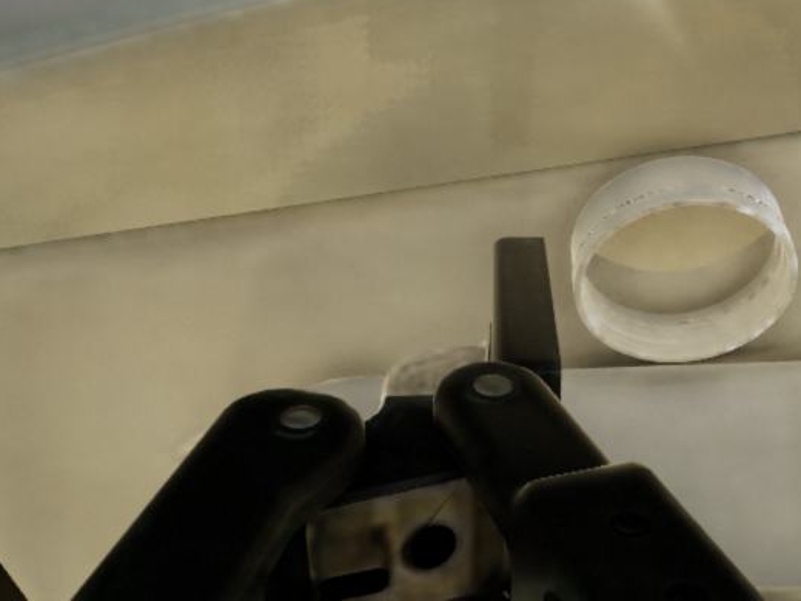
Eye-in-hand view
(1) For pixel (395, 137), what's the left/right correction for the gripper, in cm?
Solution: left by 4.5 centimeters
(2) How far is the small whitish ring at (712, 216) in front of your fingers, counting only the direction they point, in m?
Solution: 0.021 meters
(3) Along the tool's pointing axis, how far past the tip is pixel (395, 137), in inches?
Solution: 0.7 inches
